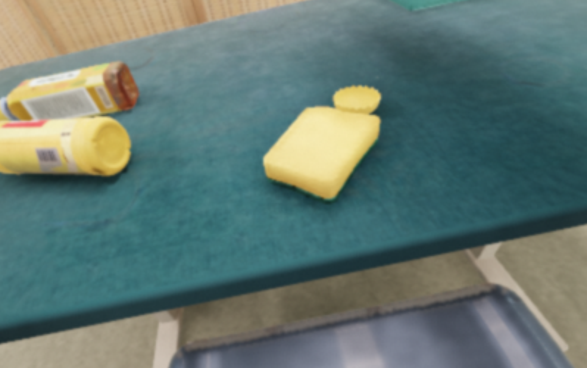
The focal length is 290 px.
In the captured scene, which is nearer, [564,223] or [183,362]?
[564,223]

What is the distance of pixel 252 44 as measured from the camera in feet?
1.782

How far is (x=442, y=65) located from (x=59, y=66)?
0.745 m

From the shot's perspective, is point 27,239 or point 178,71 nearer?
point 27,239

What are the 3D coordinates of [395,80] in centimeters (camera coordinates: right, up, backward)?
(12.4, 13.0, -38.1)

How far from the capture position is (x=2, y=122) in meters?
0.288

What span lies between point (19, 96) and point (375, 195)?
1.538 feet

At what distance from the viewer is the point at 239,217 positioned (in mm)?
242

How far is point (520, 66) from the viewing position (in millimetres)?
370

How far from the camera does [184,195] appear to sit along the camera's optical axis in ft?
0.878

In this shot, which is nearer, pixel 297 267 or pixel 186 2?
pixel 297 267

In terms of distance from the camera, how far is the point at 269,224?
0.768 feet

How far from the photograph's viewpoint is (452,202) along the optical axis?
234 mm

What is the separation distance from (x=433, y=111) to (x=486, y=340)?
387 millimetres

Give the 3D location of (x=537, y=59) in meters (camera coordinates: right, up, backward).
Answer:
(0.287, 0.148, -0.378)

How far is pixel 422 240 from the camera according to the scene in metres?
0.216

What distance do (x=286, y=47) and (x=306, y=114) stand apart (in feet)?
0.892
